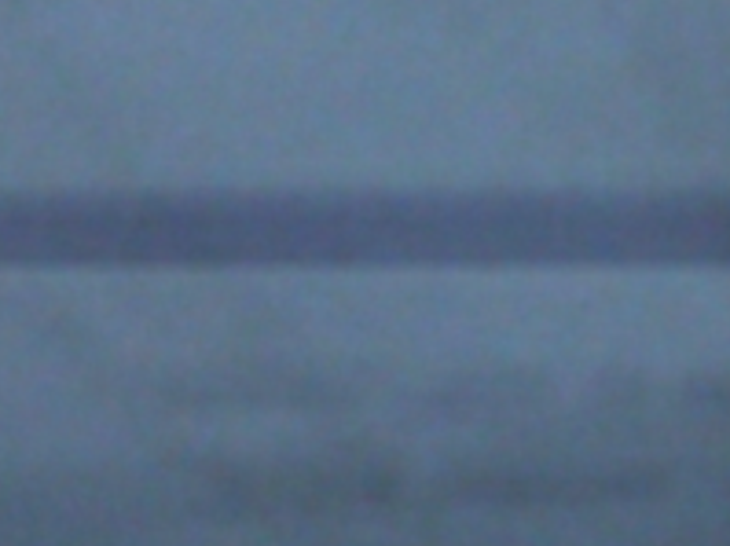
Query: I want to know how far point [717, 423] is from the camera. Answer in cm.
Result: That's 8.6 cm.
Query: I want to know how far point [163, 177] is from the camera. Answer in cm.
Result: That's 8.0 cm.
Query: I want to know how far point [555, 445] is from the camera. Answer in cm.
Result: That's 8.7 cm.
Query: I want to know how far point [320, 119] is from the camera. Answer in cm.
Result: That's 7.9 cm.
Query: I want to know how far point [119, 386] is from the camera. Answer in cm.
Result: That's 8.5 cm.
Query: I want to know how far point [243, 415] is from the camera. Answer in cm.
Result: That's 8.5 cm.
